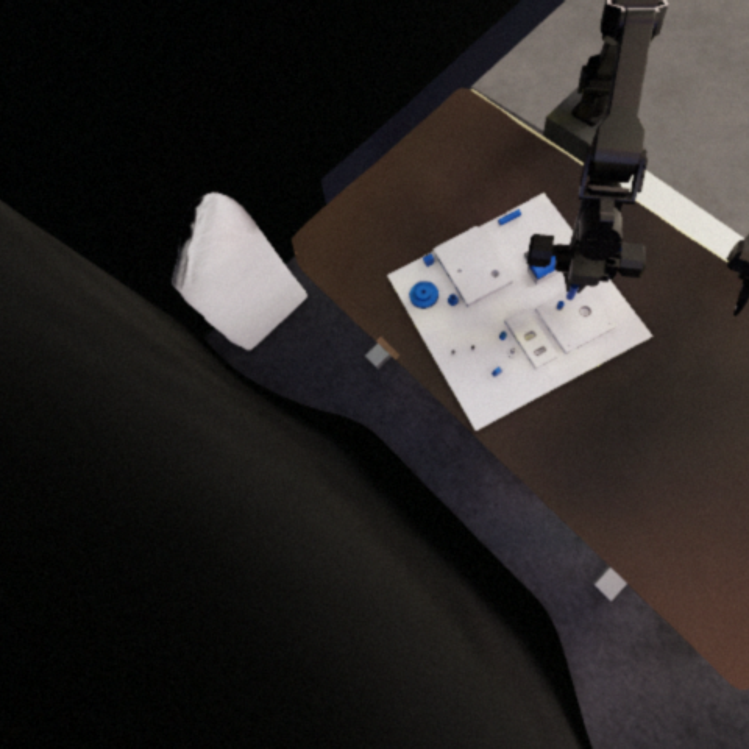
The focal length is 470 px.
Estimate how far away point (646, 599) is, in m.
0.78
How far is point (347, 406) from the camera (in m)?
1.84
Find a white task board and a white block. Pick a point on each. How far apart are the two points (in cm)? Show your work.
White task board: pixel (528, 365), depth ≈ 91.8 cm
White block: pixel (228, 244), depth ≈ 156.0 cm
Difference in the image plane ≈ 92.0 cm
Depth difference = 156.0 - 91.8 = 64.2 cm
Straight-line distance = √(difference in the image plane² + depth difference²) = √(92.0² + 64.2²) = 112.2 cm
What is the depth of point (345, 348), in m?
1.92
